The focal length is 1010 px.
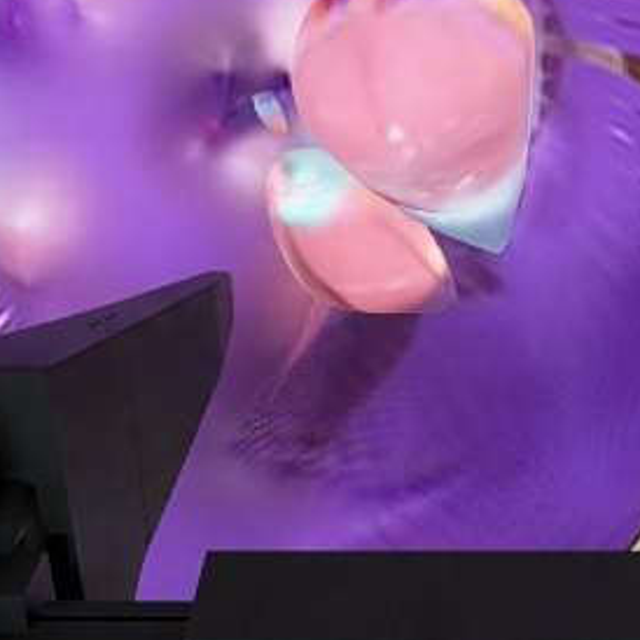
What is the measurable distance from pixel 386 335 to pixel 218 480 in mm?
70

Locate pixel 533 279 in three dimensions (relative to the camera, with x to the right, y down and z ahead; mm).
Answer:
(69, -13, 322)

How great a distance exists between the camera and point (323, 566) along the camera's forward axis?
0.097 metres

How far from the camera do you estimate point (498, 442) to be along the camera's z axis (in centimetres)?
31.7

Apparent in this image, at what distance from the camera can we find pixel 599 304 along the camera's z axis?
11.85 inches

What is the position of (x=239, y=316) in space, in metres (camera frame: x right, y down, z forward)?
(-0.026, -0.002, 0.342)

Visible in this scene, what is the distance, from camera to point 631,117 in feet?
0.907

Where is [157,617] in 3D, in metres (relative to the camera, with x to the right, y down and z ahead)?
(-0.018, 0.034, 0.127)

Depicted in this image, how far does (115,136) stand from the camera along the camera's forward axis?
30.8 centimetres

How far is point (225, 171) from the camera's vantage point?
318 mm

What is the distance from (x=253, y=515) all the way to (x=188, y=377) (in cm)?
16.8

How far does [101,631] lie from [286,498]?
21.1cm

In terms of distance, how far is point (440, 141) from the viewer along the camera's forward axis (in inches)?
10.29

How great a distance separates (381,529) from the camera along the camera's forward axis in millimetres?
321

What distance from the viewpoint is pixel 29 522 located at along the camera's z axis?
13.0 cm
